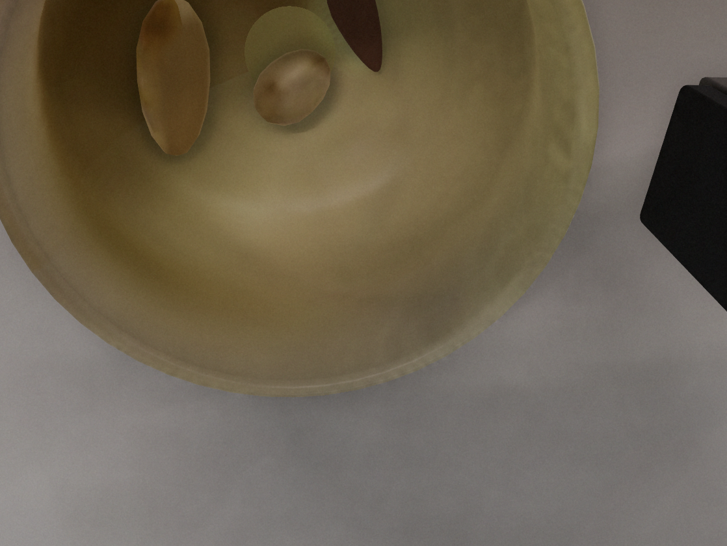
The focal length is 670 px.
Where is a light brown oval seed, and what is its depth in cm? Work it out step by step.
Location: (286, 84)
Opposite edges: (261, 115), (323, 57)
Apparent span = √((323 - 261)² + (115 - 57)²) = 85 px
Real span ≈ 1.4 cm
Depth = focal length · real span / apparent span = 670 · 1.4 / 85 = 11.0 cm
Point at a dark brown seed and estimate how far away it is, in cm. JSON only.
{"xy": [361, 6], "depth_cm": 11.0}
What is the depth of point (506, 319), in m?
0.156
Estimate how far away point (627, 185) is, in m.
0.139
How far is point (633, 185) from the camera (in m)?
0.139
